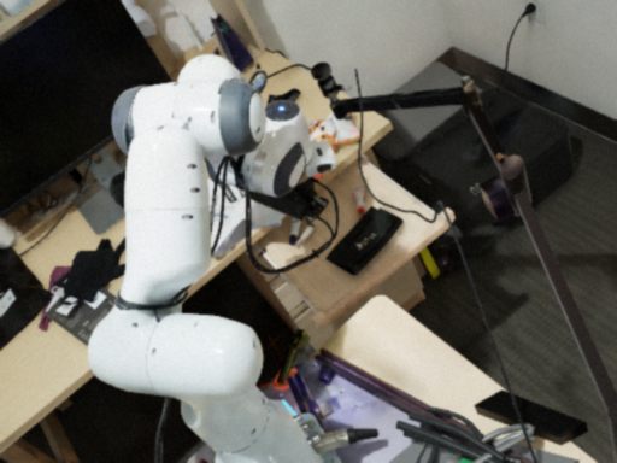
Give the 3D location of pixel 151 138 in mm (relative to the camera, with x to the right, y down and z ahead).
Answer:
(-198, -117, 954)

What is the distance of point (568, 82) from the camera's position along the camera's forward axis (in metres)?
2.483

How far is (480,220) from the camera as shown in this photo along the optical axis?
2.318 m

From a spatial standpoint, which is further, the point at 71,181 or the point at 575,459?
the point at 71,181

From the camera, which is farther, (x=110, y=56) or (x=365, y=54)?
(x=365, y=54)

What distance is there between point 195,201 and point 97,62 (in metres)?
0.949

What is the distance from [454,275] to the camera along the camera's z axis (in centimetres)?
240.1

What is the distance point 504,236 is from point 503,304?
0.256 metres

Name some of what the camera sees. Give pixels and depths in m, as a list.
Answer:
- black pouch (377, 229): 1.686 m
- black gloves (93, 273): 1.780 m
- navy bag (230, 46): 2.104 m

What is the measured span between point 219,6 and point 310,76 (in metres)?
0.397

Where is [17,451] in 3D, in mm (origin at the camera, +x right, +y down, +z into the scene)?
(-714, 540, 1863)

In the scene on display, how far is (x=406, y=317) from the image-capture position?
1373 millimetres

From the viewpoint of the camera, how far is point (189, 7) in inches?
89.16

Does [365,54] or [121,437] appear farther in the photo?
[365,54]

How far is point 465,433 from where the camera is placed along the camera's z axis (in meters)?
1.136

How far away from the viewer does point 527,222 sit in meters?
1.130

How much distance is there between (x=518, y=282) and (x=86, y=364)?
129.7 centimetres

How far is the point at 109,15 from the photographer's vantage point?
1730 mm
